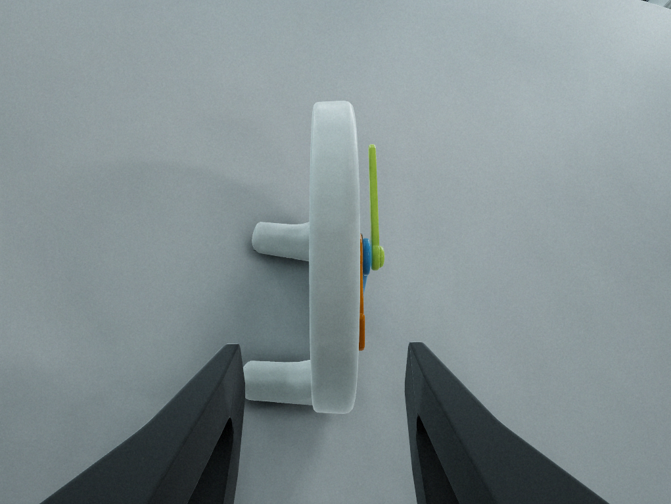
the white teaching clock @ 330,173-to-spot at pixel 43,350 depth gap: 4 centimeters
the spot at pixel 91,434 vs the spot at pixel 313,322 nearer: the spot at pixel 313,322
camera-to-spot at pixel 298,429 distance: 17 centimeters
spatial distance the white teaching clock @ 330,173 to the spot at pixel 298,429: 10 centimeters
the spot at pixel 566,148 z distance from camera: 31 centimeters
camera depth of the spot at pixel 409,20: 32 centimeters
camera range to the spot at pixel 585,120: 33 centimeters
